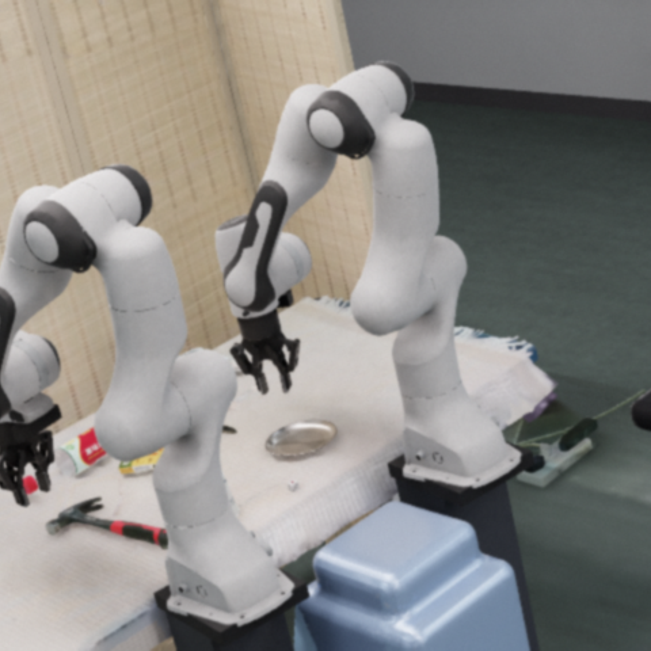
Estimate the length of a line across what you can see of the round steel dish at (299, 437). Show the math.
Actual size: about 13.7 cm
Edges: (267, 449), (336, 426)
Size in pixels = sqrt((336 - 267)^2 + (449 - 426)^2) = 73 px
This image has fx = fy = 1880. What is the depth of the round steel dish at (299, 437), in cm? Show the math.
Distance = focal length * actual size / size in pixels = 1880 * 13.7 / 73 = 352.8 cm
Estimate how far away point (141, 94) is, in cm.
408.1
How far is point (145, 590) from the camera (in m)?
3.149
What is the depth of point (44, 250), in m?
2.780
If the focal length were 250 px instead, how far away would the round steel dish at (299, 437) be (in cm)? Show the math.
Distance = focal length * actual size / size in pixels = 250 * 13.7 / 73 = 46.9 cm
